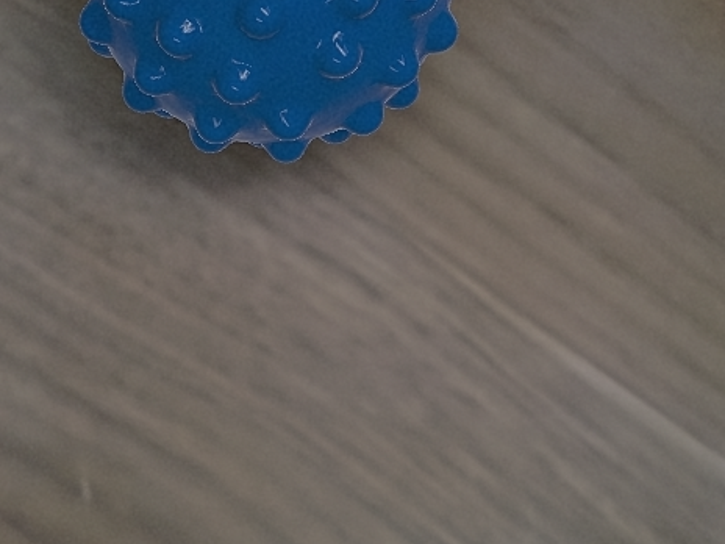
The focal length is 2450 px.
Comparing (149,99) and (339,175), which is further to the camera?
(339,175)

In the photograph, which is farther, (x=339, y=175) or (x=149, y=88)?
(x=339, y=175)

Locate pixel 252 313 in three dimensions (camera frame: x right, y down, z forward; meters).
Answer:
(-0.018, 0.007, 0.394)

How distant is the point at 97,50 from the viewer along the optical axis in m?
0.386

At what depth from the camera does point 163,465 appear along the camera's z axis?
1.262ft

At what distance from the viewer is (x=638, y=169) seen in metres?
0.406

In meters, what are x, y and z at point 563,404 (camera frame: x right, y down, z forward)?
(0.032, 0.021, 0.392)

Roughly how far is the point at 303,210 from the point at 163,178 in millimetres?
24

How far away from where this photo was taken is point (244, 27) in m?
0.355

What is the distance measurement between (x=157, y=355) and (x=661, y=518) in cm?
8.4

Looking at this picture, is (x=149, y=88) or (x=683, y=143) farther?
(x=683, y=143)

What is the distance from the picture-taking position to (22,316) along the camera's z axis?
0.392 meters

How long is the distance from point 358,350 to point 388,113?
4.2cm

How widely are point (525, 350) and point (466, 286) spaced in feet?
0.047

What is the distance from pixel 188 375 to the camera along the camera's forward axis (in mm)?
390

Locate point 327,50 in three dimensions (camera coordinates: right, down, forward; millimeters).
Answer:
(-5, -32, 359)

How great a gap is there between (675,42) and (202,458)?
0.351 feet

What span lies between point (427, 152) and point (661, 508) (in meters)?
0.070

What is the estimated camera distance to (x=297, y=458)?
0.386 metres

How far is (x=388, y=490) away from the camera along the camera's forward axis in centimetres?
38.5

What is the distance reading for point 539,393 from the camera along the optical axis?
39.2cm
